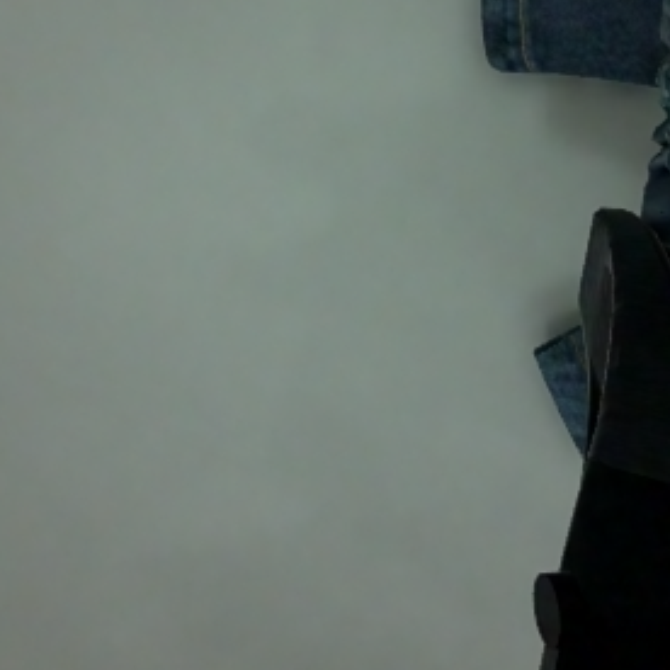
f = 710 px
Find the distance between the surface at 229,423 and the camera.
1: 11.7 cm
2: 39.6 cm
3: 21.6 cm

2

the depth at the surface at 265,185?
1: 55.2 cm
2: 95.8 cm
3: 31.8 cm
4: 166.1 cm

3

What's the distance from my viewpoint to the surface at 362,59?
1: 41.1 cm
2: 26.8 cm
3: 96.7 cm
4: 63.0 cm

2

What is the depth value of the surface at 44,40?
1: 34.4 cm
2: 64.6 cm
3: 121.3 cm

1

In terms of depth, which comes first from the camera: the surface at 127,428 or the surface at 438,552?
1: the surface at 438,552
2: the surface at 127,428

1

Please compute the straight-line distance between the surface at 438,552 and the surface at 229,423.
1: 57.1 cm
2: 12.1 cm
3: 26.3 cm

2

